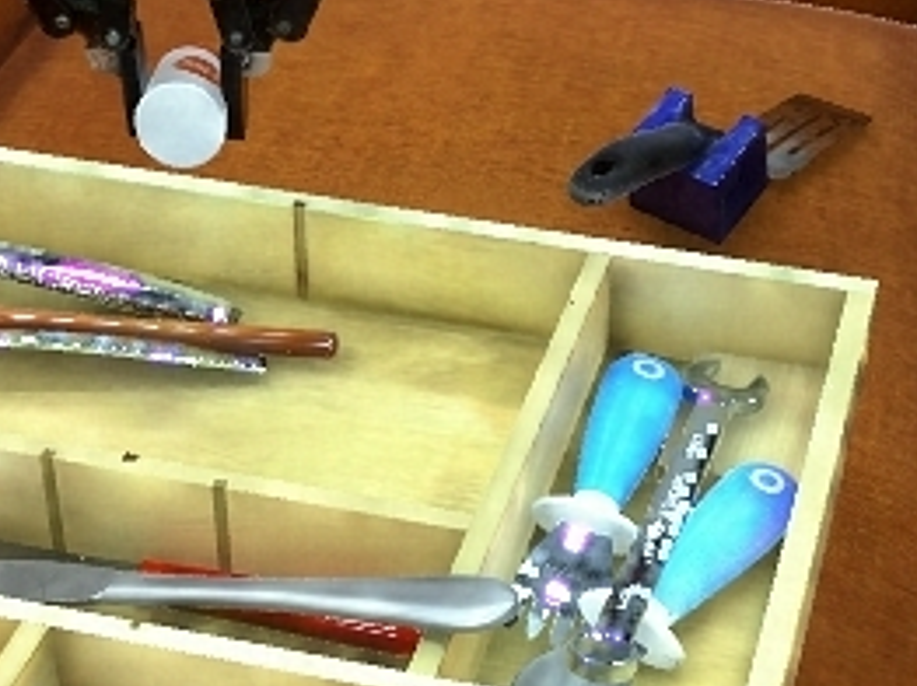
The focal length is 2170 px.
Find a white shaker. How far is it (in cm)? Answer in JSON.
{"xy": [169, 103], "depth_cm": 80.1}
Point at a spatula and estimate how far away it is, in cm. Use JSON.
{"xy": [694, 155], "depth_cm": 93.7}
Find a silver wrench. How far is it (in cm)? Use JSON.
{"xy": [698, 435], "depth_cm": 64.1}
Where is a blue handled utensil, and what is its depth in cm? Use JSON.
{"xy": [575, 523], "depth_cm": 61.4}
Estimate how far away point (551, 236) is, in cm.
68.2
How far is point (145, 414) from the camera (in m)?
0.663
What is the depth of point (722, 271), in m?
0.670
